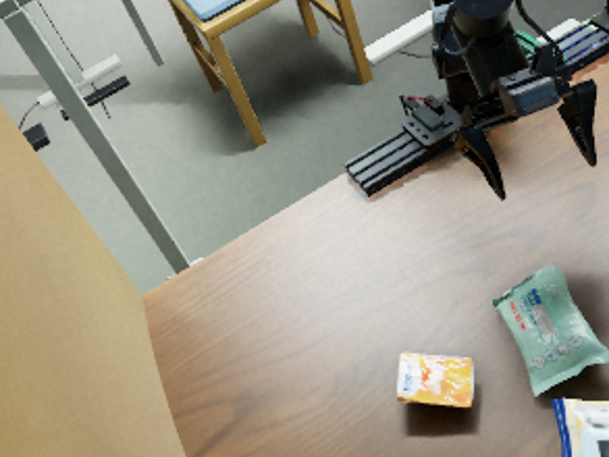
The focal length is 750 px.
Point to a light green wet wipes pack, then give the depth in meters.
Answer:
(537,310), 0.816 meters

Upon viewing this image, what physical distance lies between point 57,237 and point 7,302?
246mm

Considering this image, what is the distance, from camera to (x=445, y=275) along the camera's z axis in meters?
0.911

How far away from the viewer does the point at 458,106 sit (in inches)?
40.39

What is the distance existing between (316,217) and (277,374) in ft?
0.777

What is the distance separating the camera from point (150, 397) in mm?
836

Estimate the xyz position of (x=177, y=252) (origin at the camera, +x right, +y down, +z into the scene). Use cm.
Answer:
(-31.9, 5.9, 190.2)

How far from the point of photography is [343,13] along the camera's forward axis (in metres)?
2.140

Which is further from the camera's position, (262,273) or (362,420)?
(262,273)

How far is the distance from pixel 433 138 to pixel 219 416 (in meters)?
0.454

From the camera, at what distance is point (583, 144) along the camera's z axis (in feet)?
2.531

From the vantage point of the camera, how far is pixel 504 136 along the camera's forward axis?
3.363ft

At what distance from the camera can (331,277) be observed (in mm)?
957

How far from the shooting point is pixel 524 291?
0.836 metres

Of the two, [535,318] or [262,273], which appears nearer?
[535,318]

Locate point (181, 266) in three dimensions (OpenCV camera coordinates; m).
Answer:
(-0.315, 0.097, 1.939)

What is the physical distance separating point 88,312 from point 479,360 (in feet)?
1.361

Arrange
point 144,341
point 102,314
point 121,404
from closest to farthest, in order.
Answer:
point 121,404, point 102,314, point 144,341
